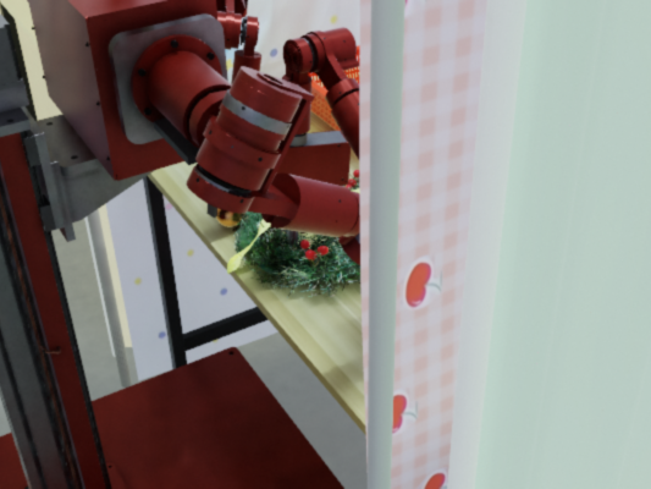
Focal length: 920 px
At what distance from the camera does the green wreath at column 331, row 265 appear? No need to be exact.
approximately 147 centimetres

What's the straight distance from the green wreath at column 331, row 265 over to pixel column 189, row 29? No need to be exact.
approximately 49 centimetres

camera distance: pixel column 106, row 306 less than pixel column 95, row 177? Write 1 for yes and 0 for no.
0

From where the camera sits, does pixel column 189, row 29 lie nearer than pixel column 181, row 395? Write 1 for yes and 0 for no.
1

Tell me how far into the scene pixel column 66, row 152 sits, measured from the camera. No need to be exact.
approximately 129 centimetres

